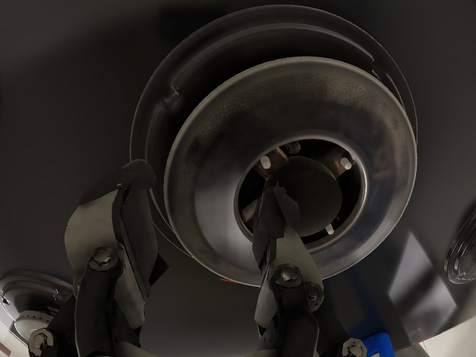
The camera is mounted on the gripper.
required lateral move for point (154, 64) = left
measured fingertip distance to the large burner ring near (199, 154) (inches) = 0.8
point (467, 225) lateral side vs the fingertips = right
